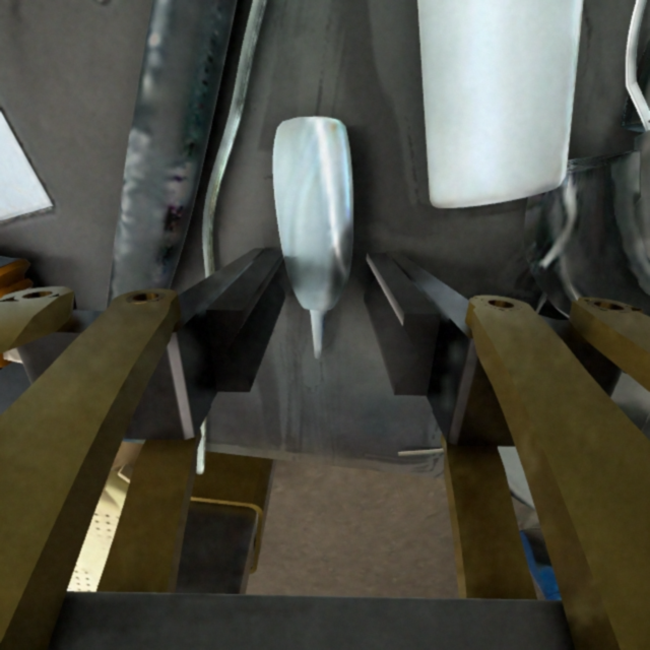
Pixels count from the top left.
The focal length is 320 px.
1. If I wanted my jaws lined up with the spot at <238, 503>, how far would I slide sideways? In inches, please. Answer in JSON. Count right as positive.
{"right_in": -4.6}
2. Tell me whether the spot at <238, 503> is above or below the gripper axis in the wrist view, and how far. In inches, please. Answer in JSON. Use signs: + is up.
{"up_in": -14.0}
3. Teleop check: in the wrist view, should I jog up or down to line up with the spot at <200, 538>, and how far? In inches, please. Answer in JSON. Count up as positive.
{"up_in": -14.1}
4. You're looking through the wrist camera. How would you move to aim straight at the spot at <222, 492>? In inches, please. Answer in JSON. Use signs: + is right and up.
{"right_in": -5.6, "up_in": -13.8}
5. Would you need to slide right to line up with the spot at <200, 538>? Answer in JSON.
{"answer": false}
